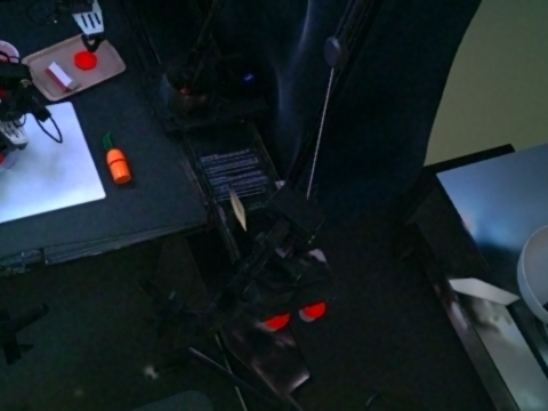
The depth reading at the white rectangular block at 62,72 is 187 centimetres.
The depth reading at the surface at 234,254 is 176 centimetres.
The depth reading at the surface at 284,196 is 141 centimetres.
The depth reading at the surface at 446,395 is 191 centimetres.
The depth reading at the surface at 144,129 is 189 centimetres.
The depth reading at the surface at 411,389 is 190 centimetres.
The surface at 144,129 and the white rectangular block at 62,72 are 24 centimetres apart.
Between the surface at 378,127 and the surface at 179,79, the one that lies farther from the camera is the surface at 179,79.
